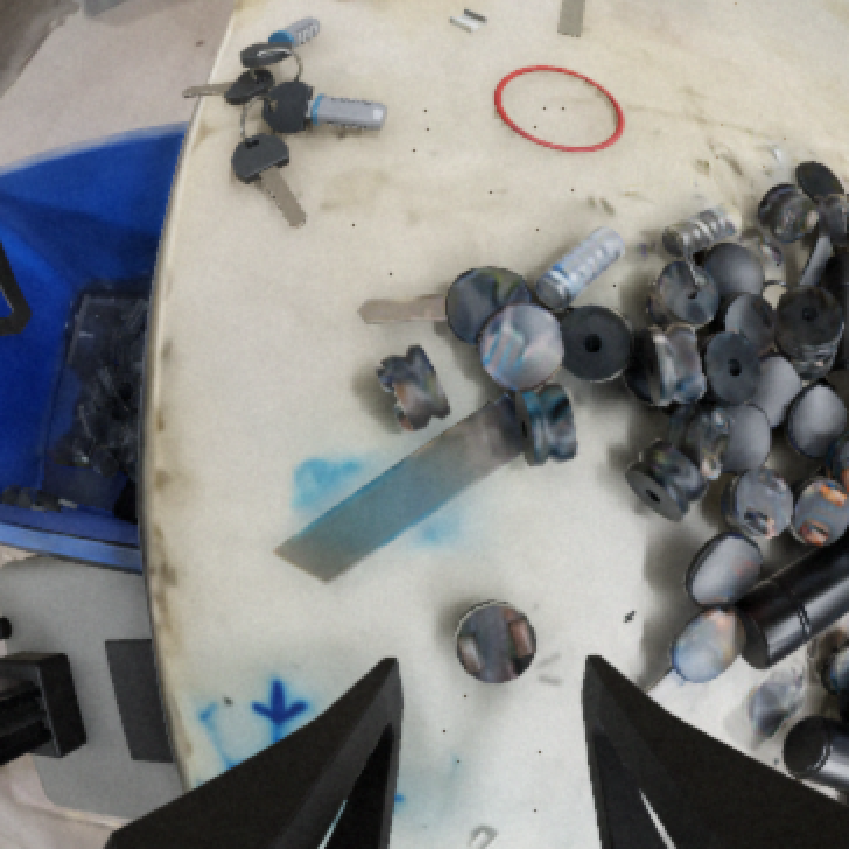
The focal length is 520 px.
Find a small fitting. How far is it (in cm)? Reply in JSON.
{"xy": [602, 327], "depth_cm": 12.6}
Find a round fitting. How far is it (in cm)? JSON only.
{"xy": [486, 630], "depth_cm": 12.4}
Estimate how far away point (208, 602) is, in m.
0.129
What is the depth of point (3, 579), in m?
0.607
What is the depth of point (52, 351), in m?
0.529
